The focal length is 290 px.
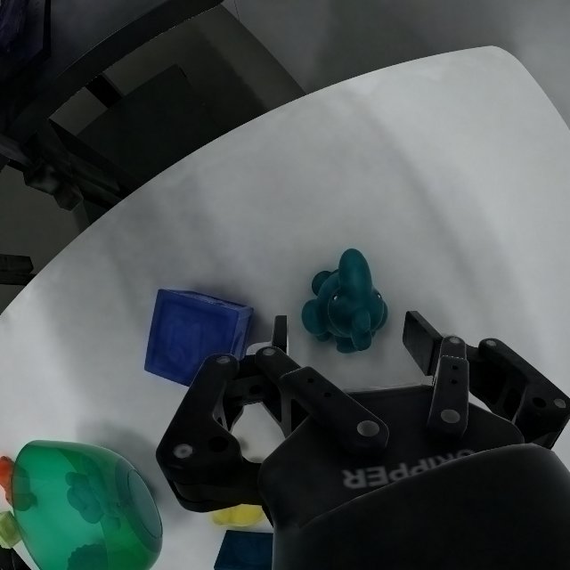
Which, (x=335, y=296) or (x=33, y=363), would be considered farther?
(x=33, y=363)

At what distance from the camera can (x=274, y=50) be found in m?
0.95

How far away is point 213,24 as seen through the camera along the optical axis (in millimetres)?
1034

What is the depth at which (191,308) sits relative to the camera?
6.54 inches

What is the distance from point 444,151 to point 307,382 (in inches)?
9.36

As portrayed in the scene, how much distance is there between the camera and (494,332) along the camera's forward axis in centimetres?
20.5

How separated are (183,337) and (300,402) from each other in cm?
10.4

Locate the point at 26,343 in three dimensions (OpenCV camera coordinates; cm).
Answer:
(-29.0, 6.5, 23.0)

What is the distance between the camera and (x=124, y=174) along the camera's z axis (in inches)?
20.93

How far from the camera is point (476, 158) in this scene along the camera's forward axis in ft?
0.70

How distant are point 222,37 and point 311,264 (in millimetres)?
1465

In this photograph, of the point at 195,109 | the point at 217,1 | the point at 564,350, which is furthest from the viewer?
the point at 195,109

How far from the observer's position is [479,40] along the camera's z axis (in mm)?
247

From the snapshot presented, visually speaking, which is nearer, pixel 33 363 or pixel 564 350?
pixel 564 350

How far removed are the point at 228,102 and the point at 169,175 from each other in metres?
1.01

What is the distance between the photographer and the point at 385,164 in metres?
0.22

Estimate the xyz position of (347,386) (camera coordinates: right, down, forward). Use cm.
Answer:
(4.8, 7.8, 21.1)
